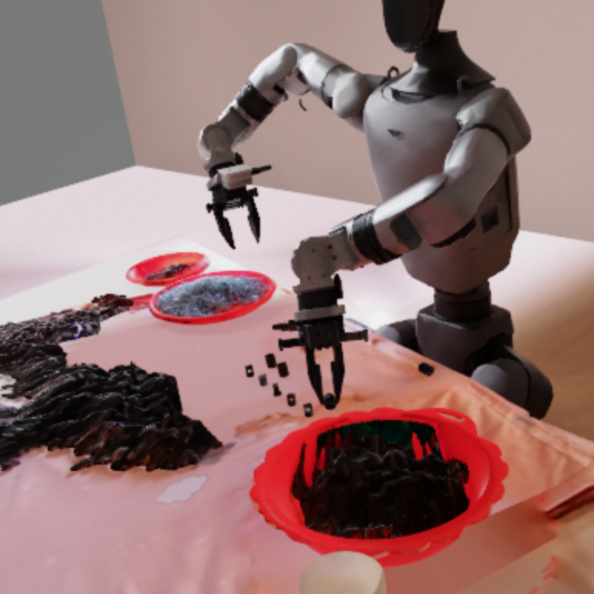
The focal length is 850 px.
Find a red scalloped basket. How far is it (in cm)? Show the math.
Position in the image: (276, 502)
Endpoints: (252, 487), (504, 487)
Span in the image = 504 - 252 = 252 px
Actual span ≈ 24.9 cm
Distance from the camera = focal length × actual span / span in the image = 850 × 24.9 / 252 = 84.0 cm
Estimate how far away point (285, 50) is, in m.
1.38
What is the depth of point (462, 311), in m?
1.30
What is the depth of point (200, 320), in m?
1.43
